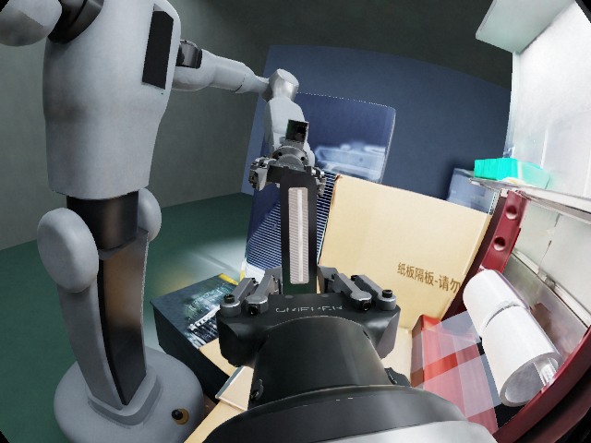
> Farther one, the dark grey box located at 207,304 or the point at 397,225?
dark grey box located at 207,304
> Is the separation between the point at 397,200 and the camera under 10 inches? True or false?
false
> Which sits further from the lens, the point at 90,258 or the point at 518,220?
point at 518,220
